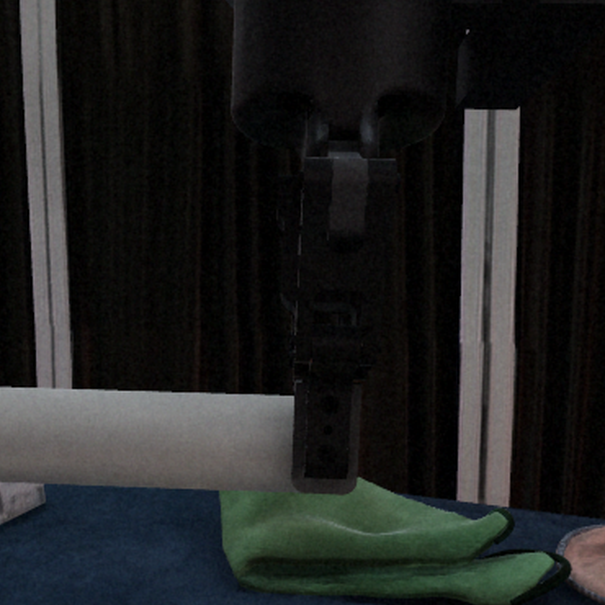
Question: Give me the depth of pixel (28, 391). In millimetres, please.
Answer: 229 mm

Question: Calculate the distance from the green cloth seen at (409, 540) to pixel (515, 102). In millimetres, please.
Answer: 224 mm

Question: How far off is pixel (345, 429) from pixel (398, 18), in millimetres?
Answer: 126 mm

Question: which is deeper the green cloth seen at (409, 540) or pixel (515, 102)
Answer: the green cloth seen at (409, 540)

